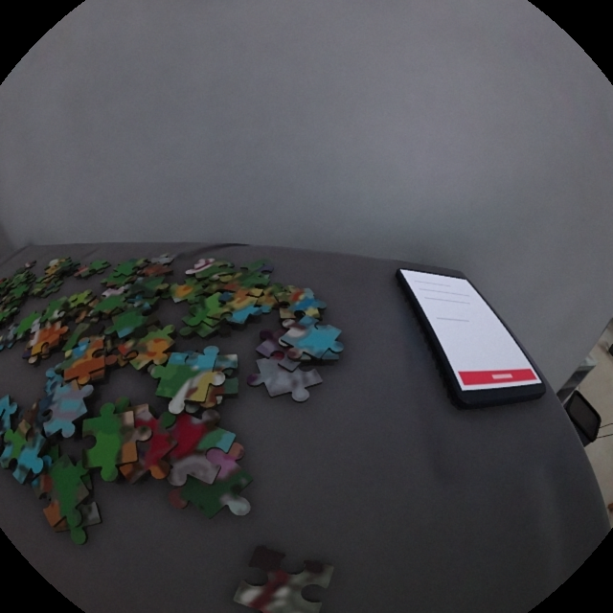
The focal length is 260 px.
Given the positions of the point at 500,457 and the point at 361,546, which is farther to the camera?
the point at 500,457

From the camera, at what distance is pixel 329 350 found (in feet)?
0.45

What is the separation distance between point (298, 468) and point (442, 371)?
9.7 centimetres

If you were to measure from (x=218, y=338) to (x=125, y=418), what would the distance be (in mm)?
70

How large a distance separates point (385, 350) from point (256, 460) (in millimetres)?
96

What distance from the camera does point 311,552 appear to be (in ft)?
0.20

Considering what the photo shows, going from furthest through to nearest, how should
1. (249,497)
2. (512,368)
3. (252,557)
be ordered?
1. (512,368)
2. (249,497)
3. (252,557)

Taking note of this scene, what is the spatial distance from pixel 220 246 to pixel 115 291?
0.12m

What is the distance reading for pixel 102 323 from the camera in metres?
0.14

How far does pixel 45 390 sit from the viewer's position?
8.6cm

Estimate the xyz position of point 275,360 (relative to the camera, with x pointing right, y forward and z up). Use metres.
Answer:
(-0.016, 0.132, -0.028)

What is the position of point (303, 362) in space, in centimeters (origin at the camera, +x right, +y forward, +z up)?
(-0.2, 13.4, -2.9)

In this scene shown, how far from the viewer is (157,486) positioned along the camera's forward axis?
7.2 centimetres

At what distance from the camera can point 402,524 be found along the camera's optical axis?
0.07 metres

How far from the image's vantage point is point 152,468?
0.07m

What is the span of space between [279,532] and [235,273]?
172mm

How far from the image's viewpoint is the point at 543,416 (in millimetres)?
106

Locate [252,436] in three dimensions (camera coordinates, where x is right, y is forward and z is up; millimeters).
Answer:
(-23, 98, -54)

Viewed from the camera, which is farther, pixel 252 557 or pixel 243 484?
pixel 243 484

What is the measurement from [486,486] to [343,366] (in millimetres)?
98

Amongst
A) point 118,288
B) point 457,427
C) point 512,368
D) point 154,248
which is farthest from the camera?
point 154,248

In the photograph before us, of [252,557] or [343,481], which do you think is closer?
[252,557]

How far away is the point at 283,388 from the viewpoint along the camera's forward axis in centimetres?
11.8
